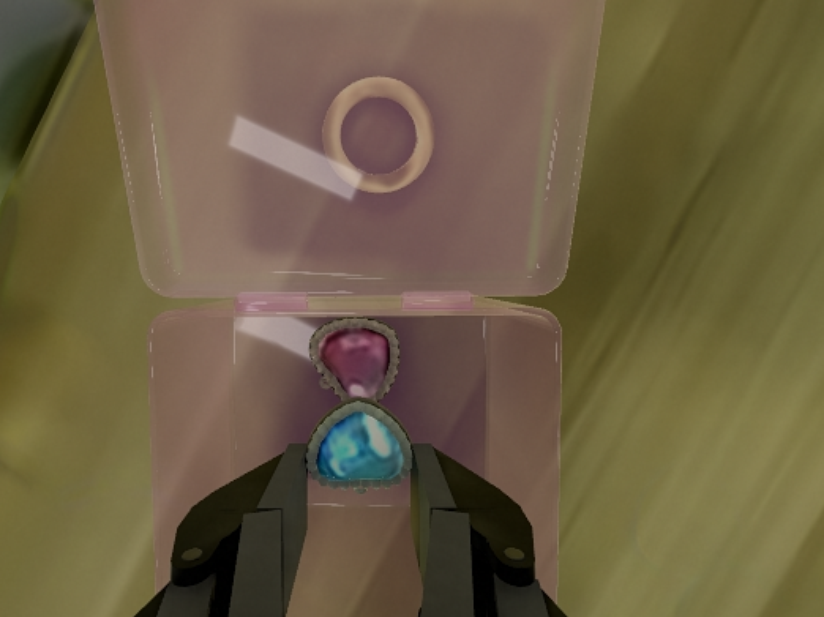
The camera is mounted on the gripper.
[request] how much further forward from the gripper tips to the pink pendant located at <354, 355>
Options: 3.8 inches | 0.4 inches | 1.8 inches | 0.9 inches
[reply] 0.4 inches
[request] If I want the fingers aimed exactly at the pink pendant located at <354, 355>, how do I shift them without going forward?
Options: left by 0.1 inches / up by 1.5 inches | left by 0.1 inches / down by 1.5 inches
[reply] left by 0.1 inches / up by 1.5 inches
